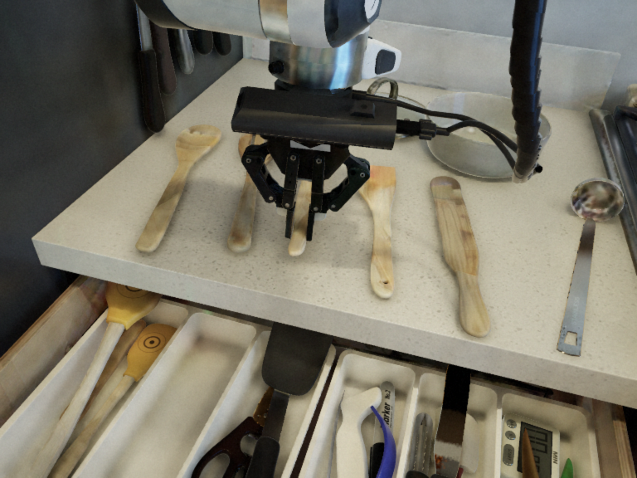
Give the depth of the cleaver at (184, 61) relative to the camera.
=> 0.844 m
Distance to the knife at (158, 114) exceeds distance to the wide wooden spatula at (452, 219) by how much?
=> 0.124 m
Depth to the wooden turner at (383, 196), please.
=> 0.713 m
